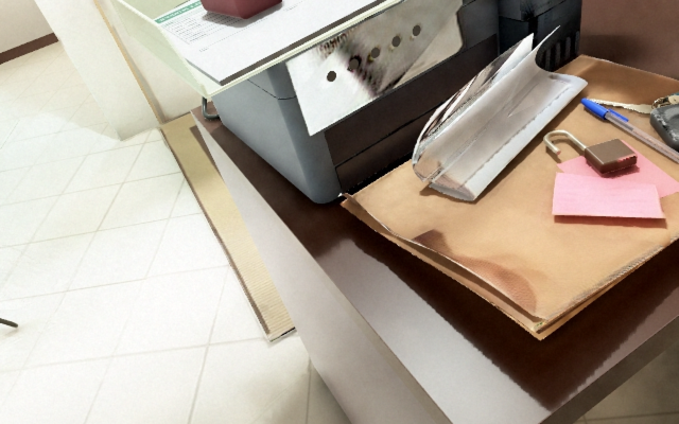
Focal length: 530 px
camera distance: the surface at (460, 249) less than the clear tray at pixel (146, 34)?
Yes
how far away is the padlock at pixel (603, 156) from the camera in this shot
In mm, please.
Somewhere near 470 mm.
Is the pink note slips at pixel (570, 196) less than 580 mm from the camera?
Yes
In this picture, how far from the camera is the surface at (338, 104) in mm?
I'd estimate 532 mm.
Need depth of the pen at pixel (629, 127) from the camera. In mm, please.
Roughly 501 mm.
